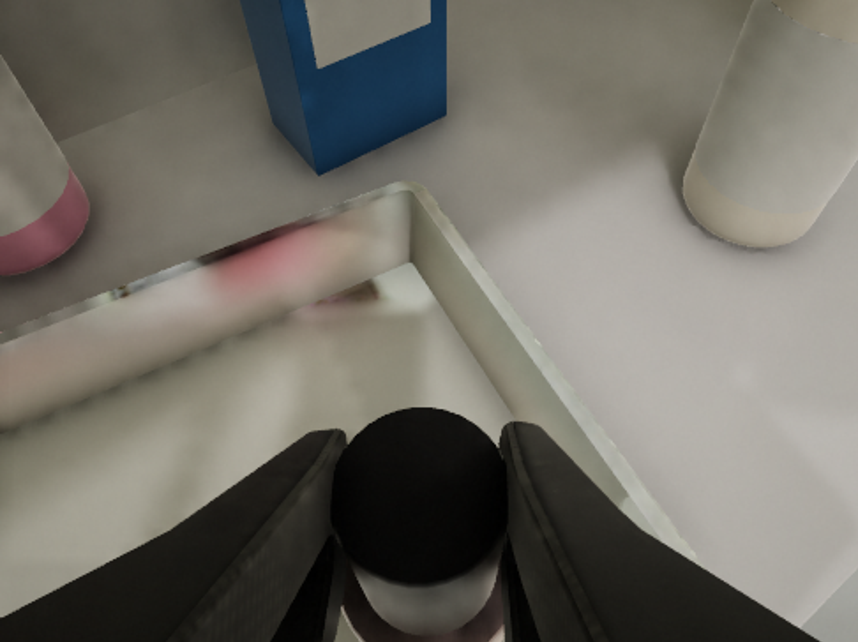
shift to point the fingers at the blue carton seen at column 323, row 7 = Left by 1.5 inches and up by 2.1 inches
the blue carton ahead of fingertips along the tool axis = 6.4 inches
